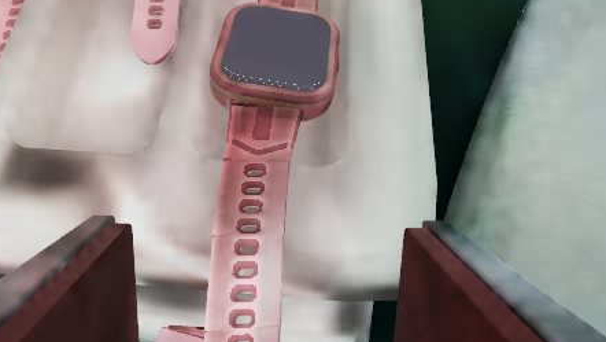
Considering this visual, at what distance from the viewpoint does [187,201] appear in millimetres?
140

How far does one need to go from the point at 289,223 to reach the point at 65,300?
9.5 centimetres

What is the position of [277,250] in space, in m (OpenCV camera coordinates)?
(-0.008, 0.021, 0.125)

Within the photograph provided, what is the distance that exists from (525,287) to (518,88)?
0.620 ft

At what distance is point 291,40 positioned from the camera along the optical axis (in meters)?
0.178

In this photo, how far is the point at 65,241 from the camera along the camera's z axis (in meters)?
0.059

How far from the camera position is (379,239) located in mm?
138

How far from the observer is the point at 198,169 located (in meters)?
0.145

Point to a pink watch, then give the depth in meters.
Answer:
[270, 63], 0.168 meters

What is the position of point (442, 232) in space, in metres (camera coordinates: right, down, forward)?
(0.018, 0.009, 0.069)

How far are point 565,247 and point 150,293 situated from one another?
0.476ft

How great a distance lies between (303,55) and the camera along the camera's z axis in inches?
6.82

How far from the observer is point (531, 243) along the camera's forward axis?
0.180 meters

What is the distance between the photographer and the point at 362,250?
136mm
